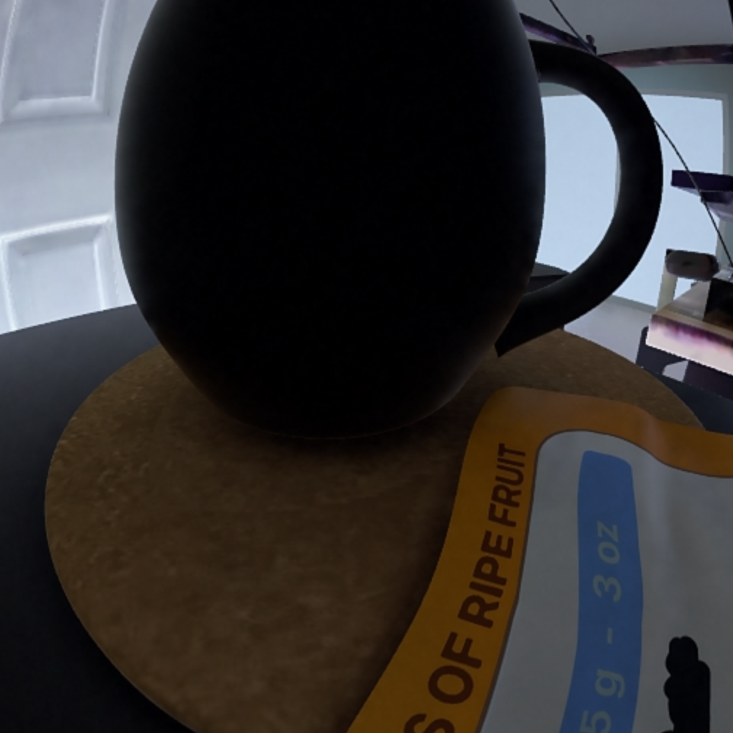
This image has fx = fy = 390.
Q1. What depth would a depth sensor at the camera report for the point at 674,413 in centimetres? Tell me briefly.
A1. It's about 8.6 cm away.

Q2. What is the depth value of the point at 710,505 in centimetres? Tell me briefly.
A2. Around 4.7 cm.

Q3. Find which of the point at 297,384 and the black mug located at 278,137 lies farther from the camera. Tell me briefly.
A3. Looks like the point at 297,384.

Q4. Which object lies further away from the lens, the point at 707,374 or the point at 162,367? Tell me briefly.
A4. The point at 707,374, by depth.

